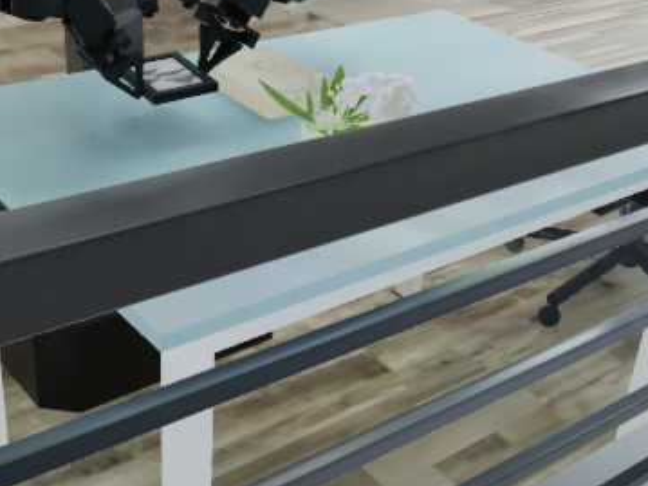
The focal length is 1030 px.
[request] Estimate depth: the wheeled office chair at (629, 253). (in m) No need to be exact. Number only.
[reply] 2.7
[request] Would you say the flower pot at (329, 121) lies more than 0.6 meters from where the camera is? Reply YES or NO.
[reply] YES
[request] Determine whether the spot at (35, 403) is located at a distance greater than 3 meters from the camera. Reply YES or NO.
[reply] NO
